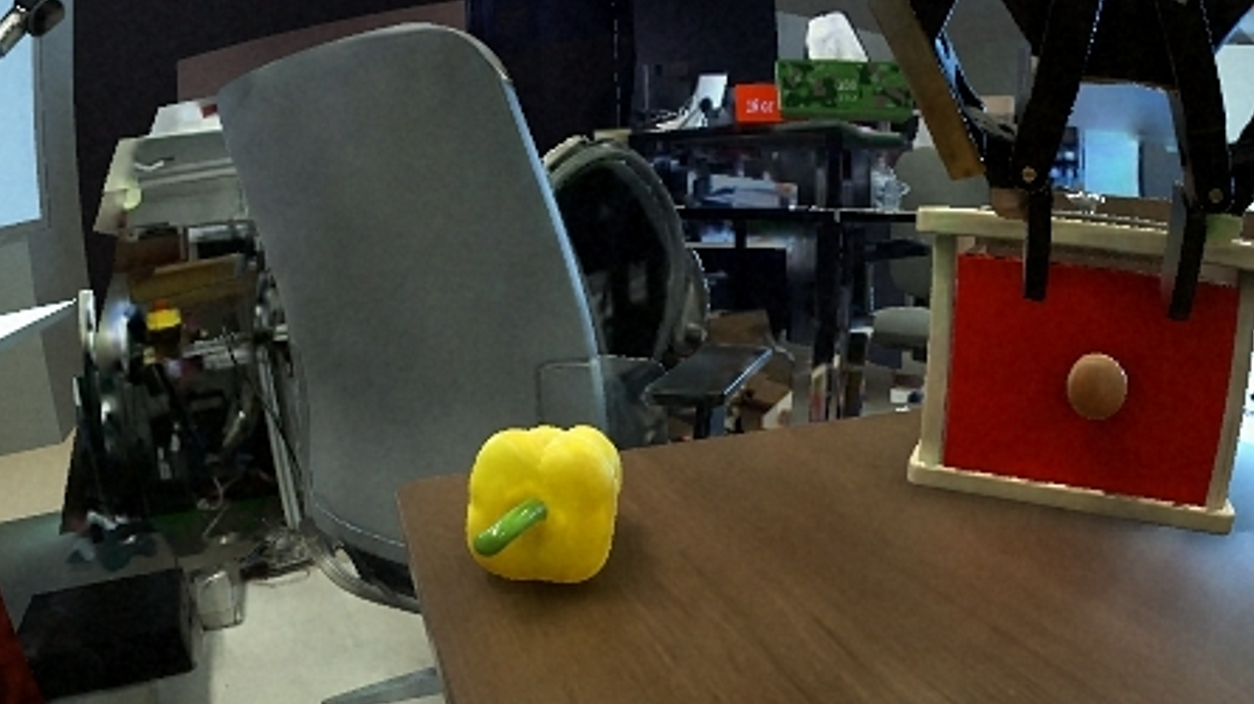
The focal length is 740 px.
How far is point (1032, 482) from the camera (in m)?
0.25
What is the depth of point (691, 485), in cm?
29.5
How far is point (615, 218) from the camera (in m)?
0.90
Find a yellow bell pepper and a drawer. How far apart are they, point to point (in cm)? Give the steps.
Yellow bell pepper: at (531, 474), depth ≈ 20.8 cm
Drawer: at (1066, 415), depth ≈ 23.9 cm
Difference in the image plane ≈ 20.2 cm
Depth difference = 23.9 - 20.8 = 3.1 cm
Distance = sqrt(difference in the image plane^2 + depth difference^2) = sqrt(20.2^2 + 3.1^2) = 20.4 cm
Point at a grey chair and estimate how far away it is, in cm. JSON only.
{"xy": [432, 178], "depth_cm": 60.9}
